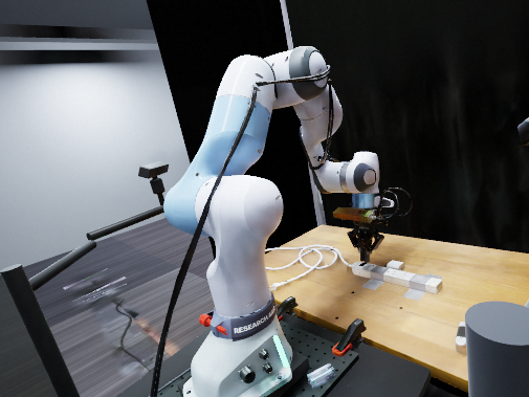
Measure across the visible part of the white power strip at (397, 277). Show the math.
True size ≈ 7.9 cm
Opposite edges: (383, 274), (409, 280)
Size in pixels = √((409 - 383)² + (280 - 274)²) = 27 px
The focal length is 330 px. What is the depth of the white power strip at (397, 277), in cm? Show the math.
Depth = focal length · true size / size in pixels = 330 · 7.9 / 27 = 96.6 cm
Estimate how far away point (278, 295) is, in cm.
105.2
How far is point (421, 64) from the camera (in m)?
1.11
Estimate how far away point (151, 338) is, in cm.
229.5
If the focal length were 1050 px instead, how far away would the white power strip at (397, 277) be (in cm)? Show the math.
Depth = focal length · true size / size in pixels = 1050 · 7.9 / 27 = 307.2 cm
